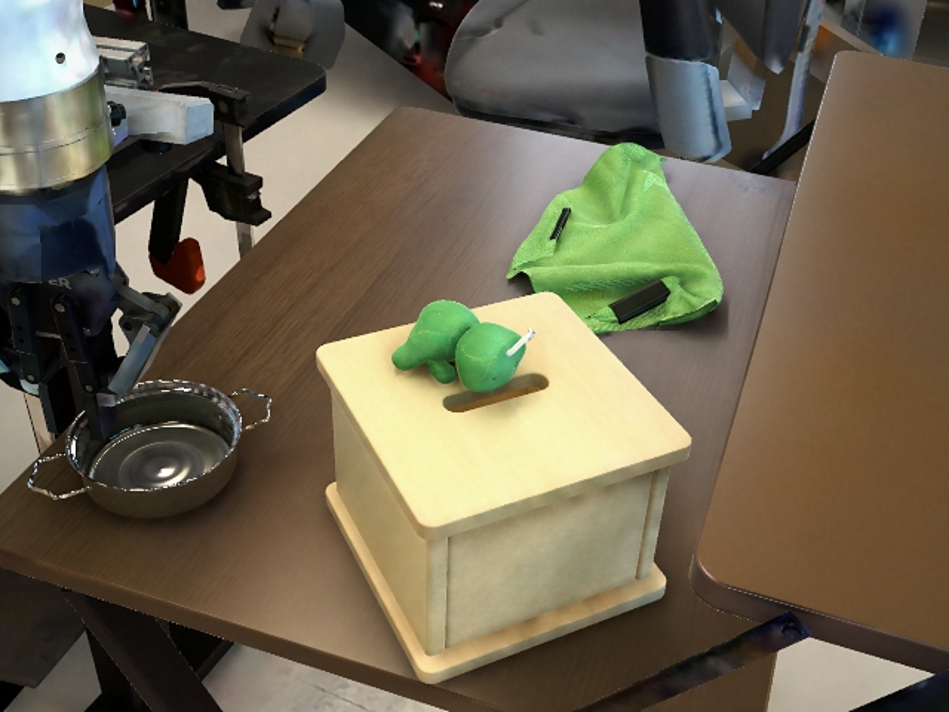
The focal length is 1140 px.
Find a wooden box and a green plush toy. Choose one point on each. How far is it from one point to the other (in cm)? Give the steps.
Wooden box: pixel (519, 521), depth: about 54.9 cm
Green plush toy: pixel (496, 356), depth: about 56.6 cm
Offset in the image plane: about 8.0 cm
Depth offset = 56.6 - 54.9 = 1.7 cm
Straight-line distance = sqrt(offset in the image plane^2 + depth offset^2) = sqrt(8.0^2 + 1.7^2) = 8.2 cm
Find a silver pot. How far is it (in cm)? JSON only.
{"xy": [183, 467], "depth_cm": 68.9}
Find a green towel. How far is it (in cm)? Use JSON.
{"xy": [604, 275], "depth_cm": 85.3}
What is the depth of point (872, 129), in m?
0.828
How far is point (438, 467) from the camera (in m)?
0.540
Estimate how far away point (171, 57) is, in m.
1.124
